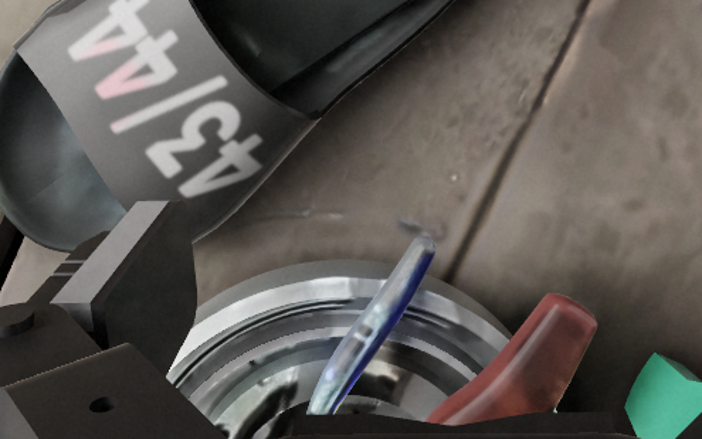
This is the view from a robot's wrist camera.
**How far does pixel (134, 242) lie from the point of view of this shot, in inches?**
The camera is 5.3 inches from pixel (134, 242).

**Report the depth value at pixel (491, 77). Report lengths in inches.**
Approximately 14.7 inches.

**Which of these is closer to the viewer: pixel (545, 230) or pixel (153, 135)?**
Pixel (153, 135) is nearer the lens.

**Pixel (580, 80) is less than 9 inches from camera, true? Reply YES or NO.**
NO

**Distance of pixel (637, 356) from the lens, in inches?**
It's 16.0 inches away.

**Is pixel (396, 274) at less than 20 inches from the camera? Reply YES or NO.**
YES

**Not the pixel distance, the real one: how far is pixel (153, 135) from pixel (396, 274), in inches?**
It comes to 4.0 inches.

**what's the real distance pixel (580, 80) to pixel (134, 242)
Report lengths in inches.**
Close to 11.0 inches.

